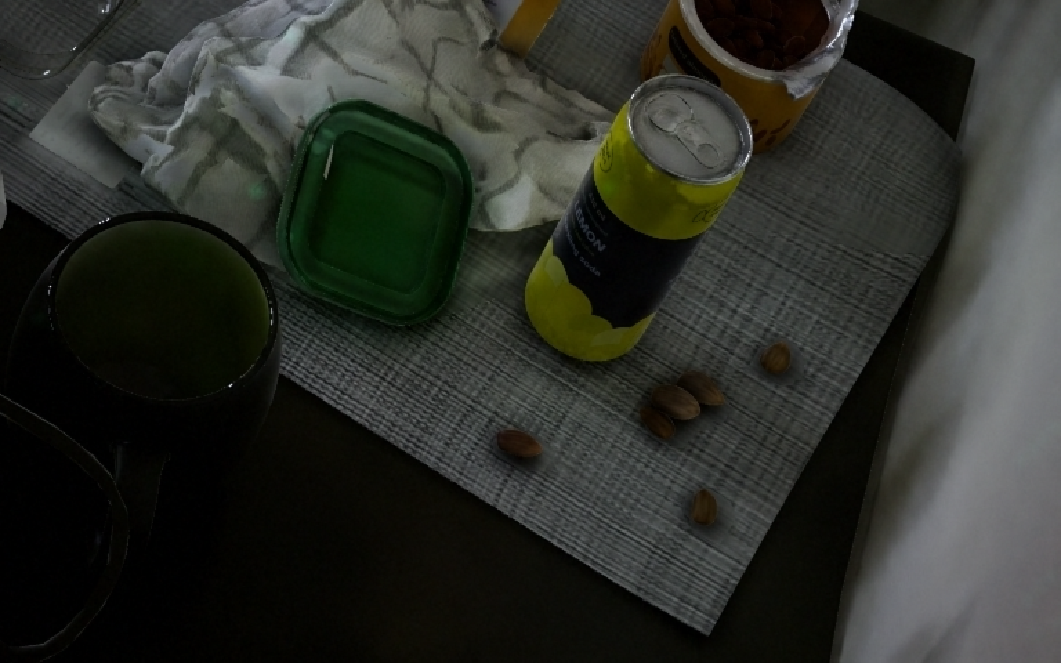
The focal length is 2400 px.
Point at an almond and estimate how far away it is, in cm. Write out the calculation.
Location: (524, 441)
Endpoints: (496, 437), (542, 449)
Size in the image = √((542 − 496)² + (449 − 437)²) = 48 px
True size ≈ 2.1 cm
Depth = focal length × true size ÷ size in the image = 2400 × 2.1 ÷ 48 = 105.0 cm
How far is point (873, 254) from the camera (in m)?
1.159
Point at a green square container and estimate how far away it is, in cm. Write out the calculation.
Location: (416, 212)
Endpoints: (348, 309), (404, 116)
Size in the image = √((404 − 348)² + (309 − 116)²) = 201 px
True size ≈ 9.0 cm
Depth = focal length × true size ÷ size in the image = 2400 × 9.0 ÷ 201 = 107.5 cm
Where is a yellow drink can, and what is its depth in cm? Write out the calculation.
Location: (640, 245)
Endpoints: (579, 186), (696, 250)
Size in the image = √((696 − 579)² + (250 − 186)²) = 133 px
True size ≈ 5.6 cm
Depth = focal length × true size ÷ size in the image = 2400 × 5.6 ÷ 133 = 101.1 cm
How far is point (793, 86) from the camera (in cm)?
112.2
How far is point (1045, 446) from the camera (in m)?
0.889
